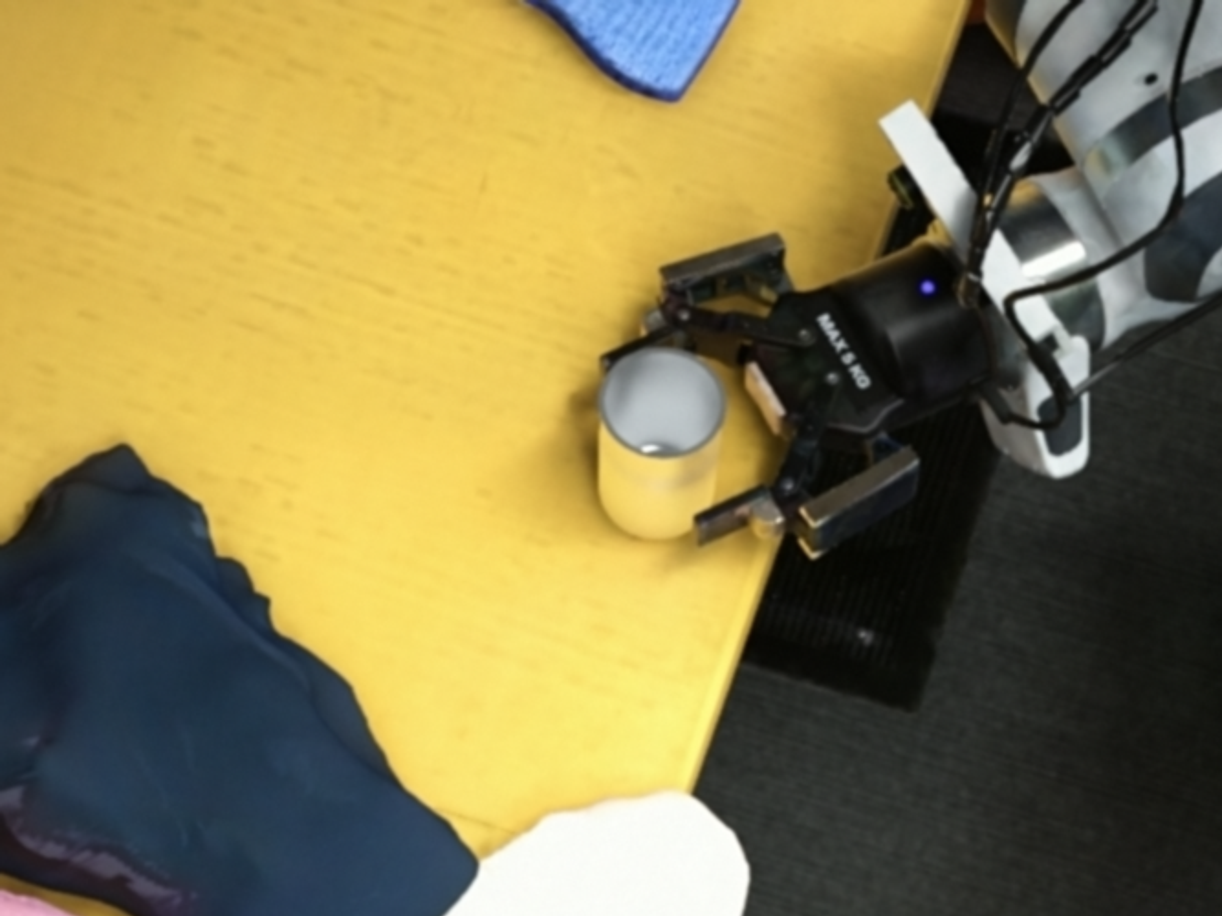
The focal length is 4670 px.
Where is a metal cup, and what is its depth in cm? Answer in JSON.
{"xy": [678, 433], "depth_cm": 216.5}
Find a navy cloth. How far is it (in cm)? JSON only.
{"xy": [257, 854], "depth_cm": 201.1}
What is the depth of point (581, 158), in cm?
225.2
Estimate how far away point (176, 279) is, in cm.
221.3
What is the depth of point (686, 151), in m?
2.256
